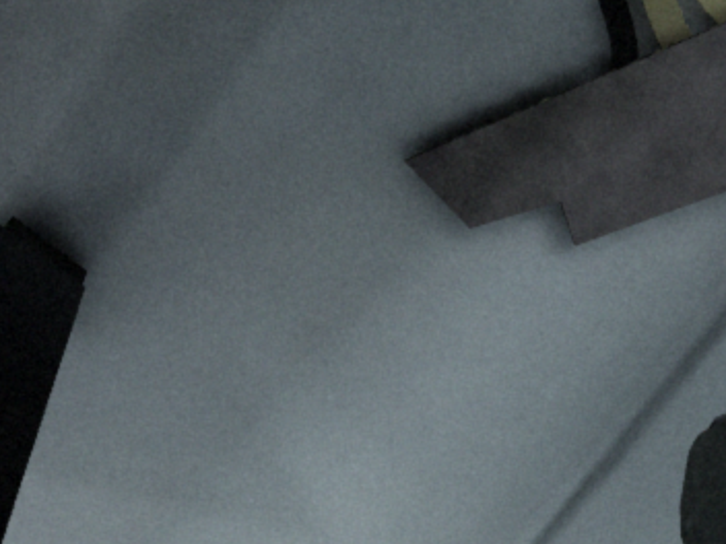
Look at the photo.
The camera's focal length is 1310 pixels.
The distance from the camera to point (x=168, y=264) is 52.8 centimetres.
Point (x=564, y=503) is at a depth of 57.7 centimetres.
The picture puts point (x=29, y=437) at a depth of 37.0 centimetres.
The real-world distance between point (x=331, y=349) and point (x=564, y=503) is approximately 12.3 centimetres.
As the crow flies, point (x=112, y=31) to point (x=436, y=89) is 12.9 centimetres.
